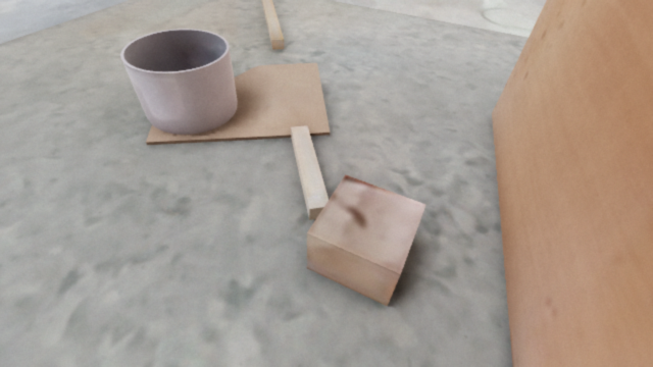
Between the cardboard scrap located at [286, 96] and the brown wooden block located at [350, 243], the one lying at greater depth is the cardboard scrap.
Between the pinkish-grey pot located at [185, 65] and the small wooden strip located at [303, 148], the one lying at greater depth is the pinkish-grey pot.
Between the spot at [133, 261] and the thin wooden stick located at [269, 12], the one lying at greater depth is the thin wooden stick located at [269, 12].
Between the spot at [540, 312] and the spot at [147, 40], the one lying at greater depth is the spot at [147, 40].
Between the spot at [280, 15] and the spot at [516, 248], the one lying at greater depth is the spot at [280, 15].
